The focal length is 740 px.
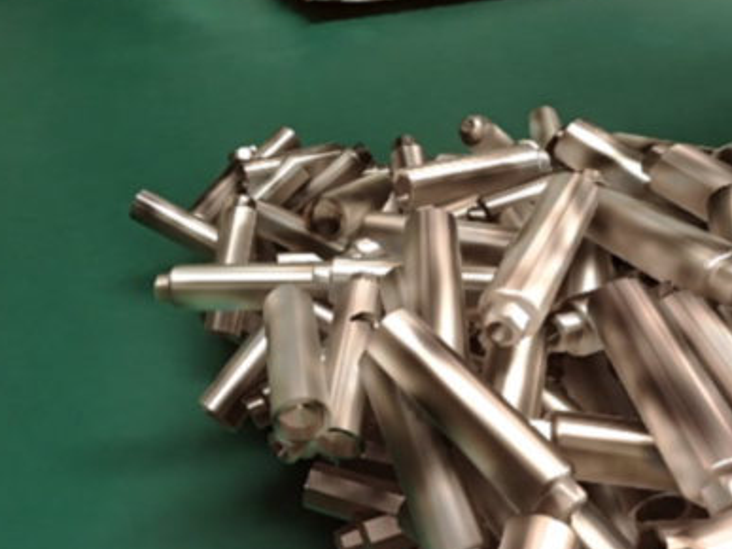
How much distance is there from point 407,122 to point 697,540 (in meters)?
0.141

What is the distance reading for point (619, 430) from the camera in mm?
60

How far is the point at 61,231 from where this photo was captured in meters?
0.135

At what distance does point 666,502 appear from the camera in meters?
0.066

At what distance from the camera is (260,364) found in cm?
7.9

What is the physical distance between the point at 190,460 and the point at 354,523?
1.23 inches

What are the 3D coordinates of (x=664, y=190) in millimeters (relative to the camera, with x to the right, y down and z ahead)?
(30, -8, 83)

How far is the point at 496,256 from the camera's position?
81 millimetres

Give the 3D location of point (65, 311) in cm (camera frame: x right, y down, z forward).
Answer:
(-5.0, 0.6, 11.8)

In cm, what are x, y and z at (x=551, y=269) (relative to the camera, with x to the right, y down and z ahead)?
(1.5, 0.0, 6.7)

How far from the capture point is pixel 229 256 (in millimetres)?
107

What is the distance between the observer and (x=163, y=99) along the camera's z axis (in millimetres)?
180

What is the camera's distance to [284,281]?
82mm

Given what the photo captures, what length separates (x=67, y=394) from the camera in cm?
10.4
